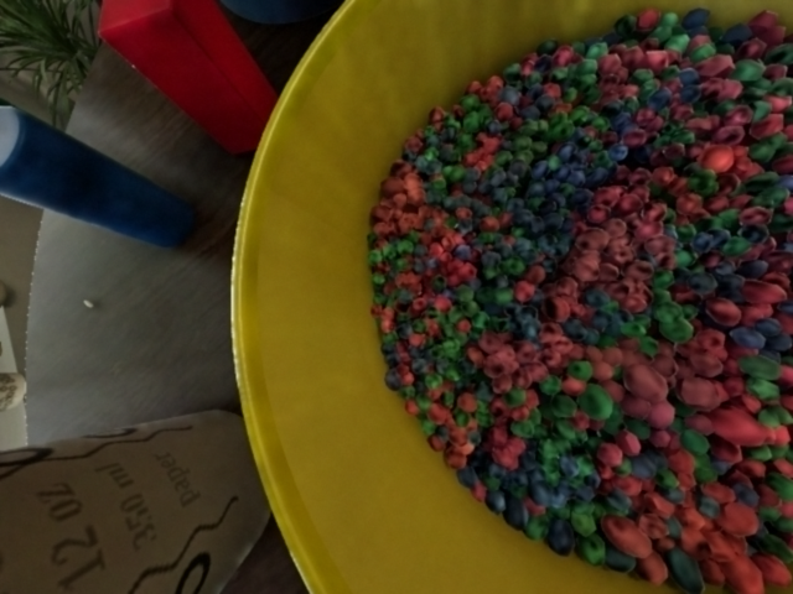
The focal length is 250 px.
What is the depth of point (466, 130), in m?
0.080
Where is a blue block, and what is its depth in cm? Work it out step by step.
Position in the image: (109, 188)
Opposite edges: (69, 217), (102, 155)
Size in the image = √((102 - 69)² + (217 - 155)²) = 70 px
True size ≈ 2.8 cm
Distance = focal length × true size / size in the image = 250 × 2.8 / 70 = 10.0 cm
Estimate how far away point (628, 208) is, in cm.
6.6
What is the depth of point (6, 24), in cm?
58.0
